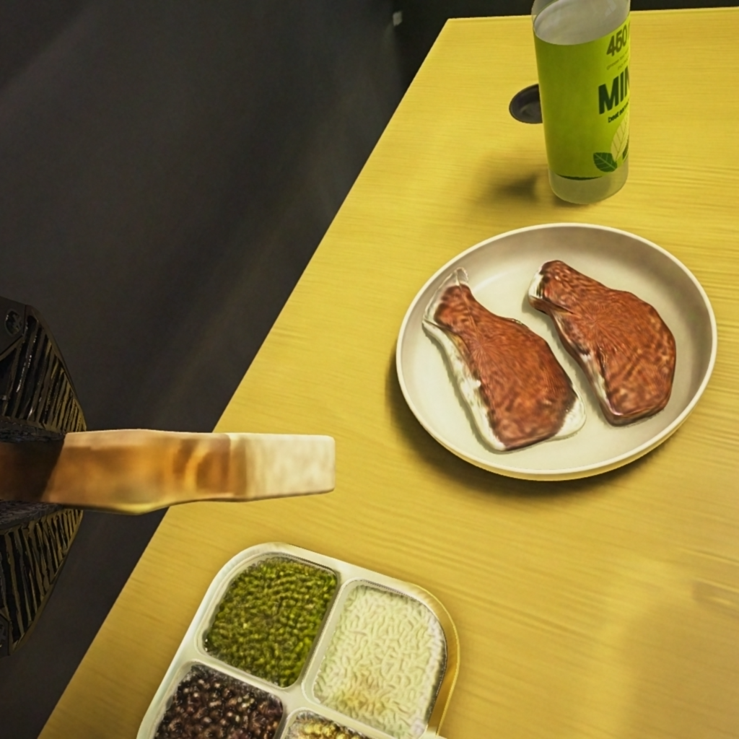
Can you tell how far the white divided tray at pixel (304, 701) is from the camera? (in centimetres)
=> About 40.2 centimetres.
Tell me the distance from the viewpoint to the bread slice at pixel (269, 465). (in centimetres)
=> About 19.7 centimetres.
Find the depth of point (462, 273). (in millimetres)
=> About 547 millimetres.
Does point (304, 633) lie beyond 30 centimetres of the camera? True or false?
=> True.
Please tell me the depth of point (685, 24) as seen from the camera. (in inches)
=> About 26.9 inches.
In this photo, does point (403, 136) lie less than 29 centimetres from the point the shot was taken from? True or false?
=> False.
